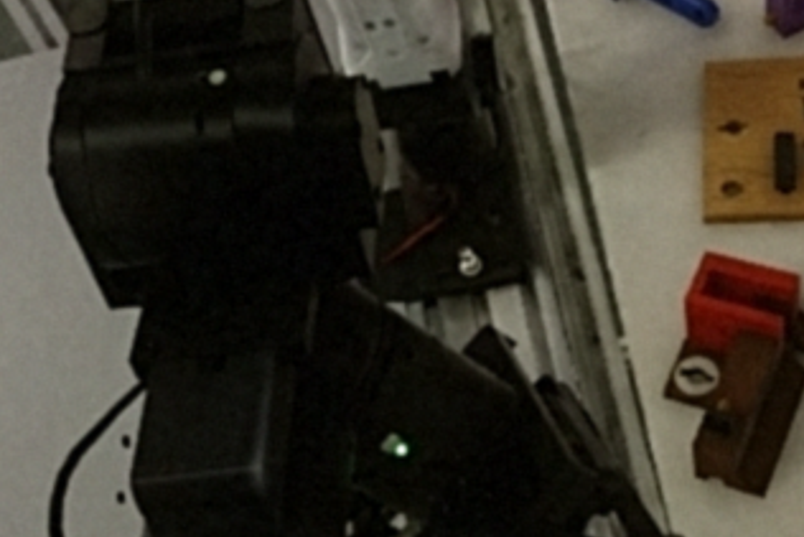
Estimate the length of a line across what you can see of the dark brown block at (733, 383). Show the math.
Real span ≈ 12.5 cm
Edges: (703, 480), (770, 267)
Span in pixels = √((770 − 703)² + (480 − 267)²) = 223 px
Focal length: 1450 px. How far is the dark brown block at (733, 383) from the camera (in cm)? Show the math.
Distance = focal length × real span / span in pixels = 1450 × 12.5 / 223 = 81.3 cm
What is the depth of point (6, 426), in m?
0.896
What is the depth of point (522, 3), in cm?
104.3
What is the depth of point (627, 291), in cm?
88.5
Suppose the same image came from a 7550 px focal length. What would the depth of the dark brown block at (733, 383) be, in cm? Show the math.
Distance = focal length × real span / span in pixels = 7550 × 12.5 / 223 = 423.2 cm
